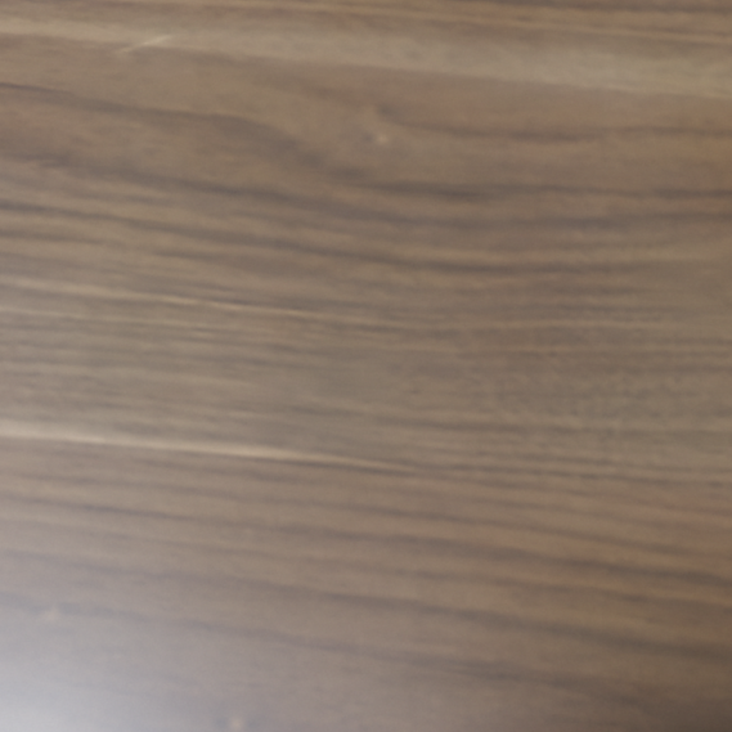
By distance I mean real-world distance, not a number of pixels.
Measure point column 12, row 175 to point column 556, row 485, straight line.

15.6 cm

Between point column 510, row 522 and point column 706, row 706, what's the distance?

6.2 cm

I need to know if point column 12, row 175 is closer than 20 cm to the camera. Yes or no?

no

